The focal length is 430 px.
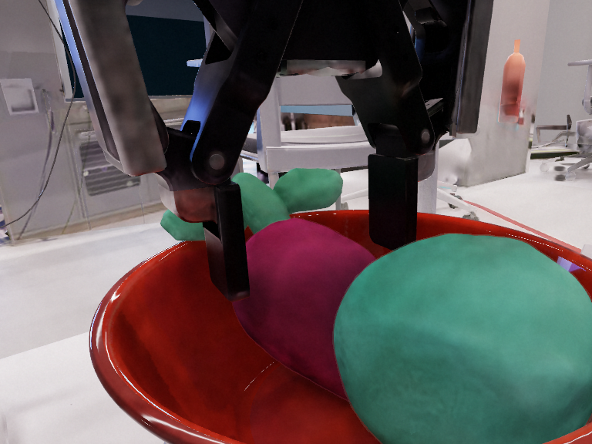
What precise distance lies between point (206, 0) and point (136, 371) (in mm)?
104

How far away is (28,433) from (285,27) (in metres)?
0.193

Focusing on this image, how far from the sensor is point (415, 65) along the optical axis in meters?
0.140

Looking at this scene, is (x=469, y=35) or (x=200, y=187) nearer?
(x=200, y=187)

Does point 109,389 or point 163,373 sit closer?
point 109,389

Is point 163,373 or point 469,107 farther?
point 469,107

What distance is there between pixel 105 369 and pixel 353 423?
0.086 metres

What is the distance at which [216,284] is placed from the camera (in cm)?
14.5

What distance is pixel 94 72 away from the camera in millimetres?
98

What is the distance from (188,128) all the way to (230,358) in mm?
89

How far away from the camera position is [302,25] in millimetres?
125

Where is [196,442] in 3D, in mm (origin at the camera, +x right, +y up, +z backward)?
(-17, -37, -74)

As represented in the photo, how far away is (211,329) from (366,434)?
0.229 feet

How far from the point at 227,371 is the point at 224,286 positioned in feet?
0.151

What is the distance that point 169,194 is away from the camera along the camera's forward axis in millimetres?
123

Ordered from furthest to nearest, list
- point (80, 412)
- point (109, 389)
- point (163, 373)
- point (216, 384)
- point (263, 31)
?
point (80, 412), point (216, 384), point (163, 373), point (263, 31), point (109, 389)

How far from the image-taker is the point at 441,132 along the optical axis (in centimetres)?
16.5

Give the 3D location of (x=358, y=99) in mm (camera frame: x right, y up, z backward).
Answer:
(24, 46, -161)

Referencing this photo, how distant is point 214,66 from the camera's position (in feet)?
0.414

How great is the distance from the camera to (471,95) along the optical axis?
6.11 inches

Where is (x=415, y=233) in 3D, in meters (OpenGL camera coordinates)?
(0.047, -0.004, -0.166)

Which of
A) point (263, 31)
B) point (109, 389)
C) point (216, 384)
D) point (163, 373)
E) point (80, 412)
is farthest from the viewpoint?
point (80, 412)

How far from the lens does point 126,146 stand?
0.341 ft
